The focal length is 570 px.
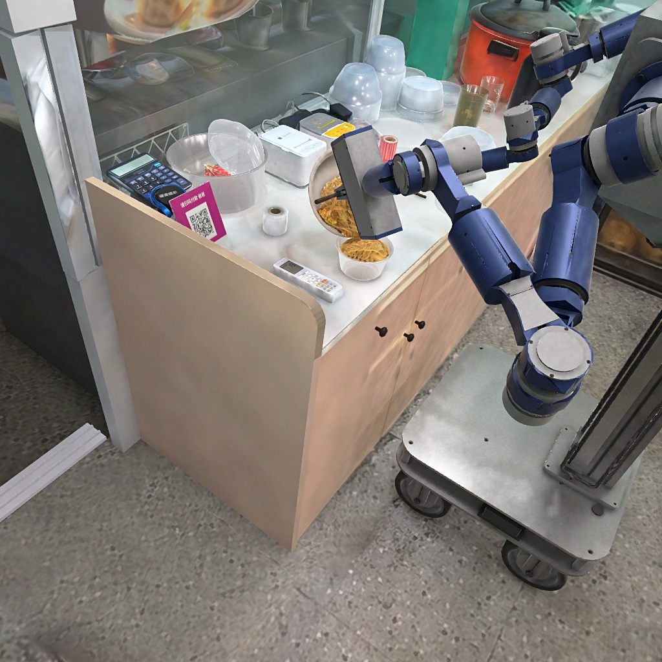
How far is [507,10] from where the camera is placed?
1.971 m

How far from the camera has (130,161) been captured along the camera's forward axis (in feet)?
4.161

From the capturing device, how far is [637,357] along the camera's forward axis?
45.91 inches

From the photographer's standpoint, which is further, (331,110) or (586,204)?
(331,110)

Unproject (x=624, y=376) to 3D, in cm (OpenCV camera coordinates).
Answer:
(61.8, 9.6, 120.7)

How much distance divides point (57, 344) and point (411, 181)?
1569 millimetres

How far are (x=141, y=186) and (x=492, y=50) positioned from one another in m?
1.342

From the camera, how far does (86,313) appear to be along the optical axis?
1385mm

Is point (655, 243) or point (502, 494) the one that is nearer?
point (655, 243)

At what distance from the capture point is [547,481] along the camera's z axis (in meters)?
1.447

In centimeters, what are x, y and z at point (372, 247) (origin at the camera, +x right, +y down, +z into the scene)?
(8.8, -17.9, 123.4)

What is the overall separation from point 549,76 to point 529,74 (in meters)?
0.660

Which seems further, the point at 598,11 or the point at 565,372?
the point at 598,11

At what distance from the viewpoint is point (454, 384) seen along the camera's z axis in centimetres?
165.2

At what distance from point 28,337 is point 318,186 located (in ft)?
4.366

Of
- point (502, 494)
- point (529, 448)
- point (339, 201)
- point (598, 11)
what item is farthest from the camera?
point (598, 11)

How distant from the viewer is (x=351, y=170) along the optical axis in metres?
0.823

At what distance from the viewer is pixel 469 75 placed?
2.103m

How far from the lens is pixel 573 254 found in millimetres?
637

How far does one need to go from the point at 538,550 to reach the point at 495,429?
31.4 centimetres

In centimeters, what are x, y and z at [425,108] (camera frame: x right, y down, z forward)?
(30.5, -71.9, 185.8)

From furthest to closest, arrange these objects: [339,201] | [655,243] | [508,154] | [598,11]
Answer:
1. [598,11]
2. [339,201]
3. [508,154]
4. [655,243]

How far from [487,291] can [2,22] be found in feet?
3.021
